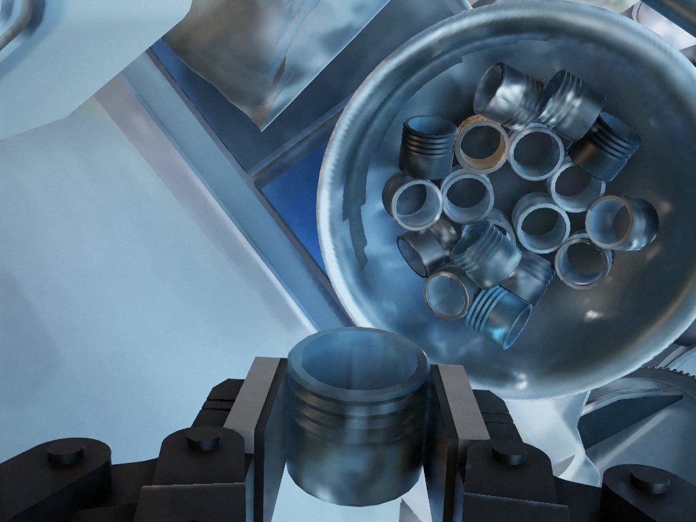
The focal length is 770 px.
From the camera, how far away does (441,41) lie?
34.7 cm

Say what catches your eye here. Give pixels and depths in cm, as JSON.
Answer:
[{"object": "steel sleeve", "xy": [372, 395], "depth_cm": 13.9}]

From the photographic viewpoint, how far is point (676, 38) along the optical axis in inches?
38.27

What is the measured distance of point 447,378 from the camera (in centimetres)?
14.4

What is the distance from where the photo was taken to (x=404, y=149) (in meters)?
0.402

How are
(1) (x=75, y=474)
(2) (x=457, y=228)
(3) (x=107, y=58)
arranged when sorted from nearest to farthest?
(1) (x=75, y=474) → (3) (x=107, y=58) → (2) (x=457, y=228)

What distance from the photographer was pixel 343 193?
37.9cm

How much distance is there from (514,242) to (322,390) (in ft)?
0.956

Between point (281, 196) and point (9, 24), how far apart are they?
0.272 metres

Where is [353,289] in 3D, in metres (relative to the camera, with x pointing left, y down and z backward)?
(-0.003, 0.015, -0.393)

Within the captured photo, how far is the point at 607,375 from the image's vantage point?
39.3 cm

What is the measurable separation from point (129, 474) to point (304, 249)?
352 mm

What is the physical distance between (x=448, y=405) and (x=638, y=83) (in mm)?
292

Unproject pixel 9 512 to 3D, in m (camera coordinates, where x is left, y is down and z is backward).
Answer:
(0.041, 0.030, -0.092)

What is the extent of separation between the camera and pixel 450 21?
0.343 meters

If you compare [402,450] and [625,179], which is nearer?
[402,450]

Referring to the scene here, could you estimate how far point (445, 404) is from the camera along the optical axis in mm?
132
